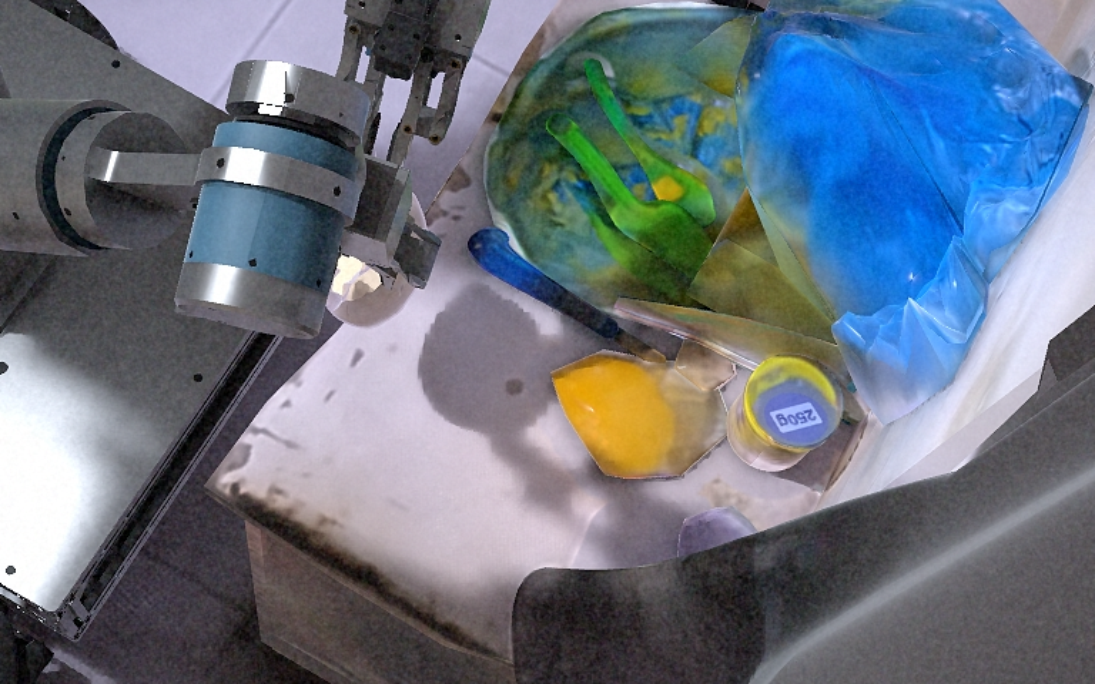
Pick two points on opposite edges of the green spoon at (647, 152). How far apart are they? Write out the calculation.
Actual size ≈ 15.7 cm
Edge pixels: (588, 84), (709, 224)
Apparent size = √((709 - 588)² + (224 - 84)²) = 185 px
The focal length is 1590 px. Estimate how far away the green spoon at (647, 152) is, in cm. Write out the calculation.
Depth = focal length · actual size / apparent size = 1590 · 15.7 / 185 = 134.9 cm
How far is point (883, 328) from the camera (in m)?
1.090
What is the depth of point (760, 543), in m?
0.893
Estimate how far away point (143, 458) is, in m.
1.615
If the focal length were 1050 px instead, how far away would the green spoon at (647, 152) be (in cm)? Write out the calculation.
Depth = focal length · actual size / apparent size = 1050 · 15.7 / 185 = 89.1 cm
